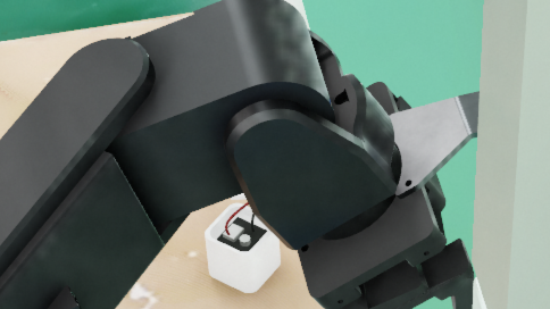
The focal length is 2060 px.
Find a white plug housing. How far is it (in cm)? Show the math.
Pixel: (242, 250)
Endpoints: (212, 223), (269, 276)
Apparent size = sqrt((269 - 212)^2 + (276 - 223)^2) = 78 px
Physical size ≈ 4.3 cm
Depth = focal length * physical size / apparent size = 2060 * 4.3 / 78 = 113.6 cm
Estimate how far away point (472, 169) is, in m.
1.191
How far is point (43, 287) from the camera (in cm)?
83.1
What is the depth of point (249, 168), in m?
0.866
